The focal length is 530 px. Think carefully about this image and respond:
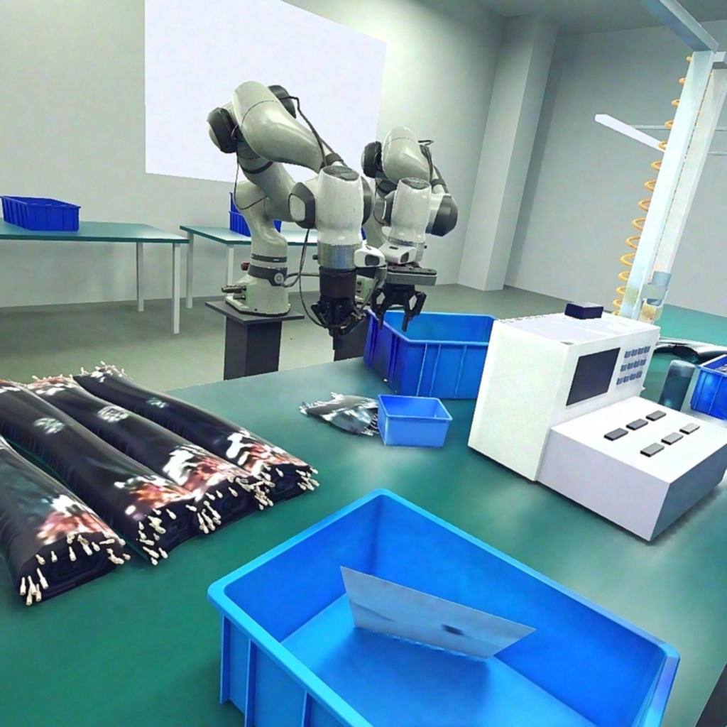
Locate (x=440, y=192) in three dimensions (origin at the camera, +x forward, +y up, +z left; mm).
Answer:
(1322, 428, -193)

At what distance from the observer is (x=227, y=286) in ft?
5.406

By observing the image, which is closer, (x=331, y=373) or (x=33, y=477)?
(x=33, y=477)

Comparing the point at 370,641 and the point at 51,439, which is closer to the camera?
the point at 370,641

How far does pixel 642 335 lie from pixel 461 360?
0.440 metres

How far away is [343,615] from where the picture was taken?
2.241 feet

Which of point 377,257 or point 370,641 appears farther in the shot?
point 377,257

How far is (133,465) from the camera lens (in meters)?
0.850

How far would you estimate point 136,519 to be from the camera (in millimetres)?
741

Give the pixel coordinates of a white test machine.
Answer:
[596,436]

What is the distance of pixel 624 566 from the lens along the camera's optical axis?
86.7cm

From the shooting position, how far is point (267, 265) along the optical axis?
1.604 metres

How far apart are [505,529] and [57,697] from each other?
0.681 meters

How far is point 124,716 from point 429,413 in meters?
0.864

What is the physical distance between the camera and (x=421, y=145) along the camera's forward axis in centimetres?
158.2

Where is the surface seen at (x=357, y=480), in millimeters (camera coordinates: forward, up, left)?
(1014, -224, 12)

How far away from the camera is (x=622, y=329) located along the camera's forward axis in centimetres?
117.3

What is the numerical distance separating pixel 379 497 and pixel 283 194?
1.056 meters
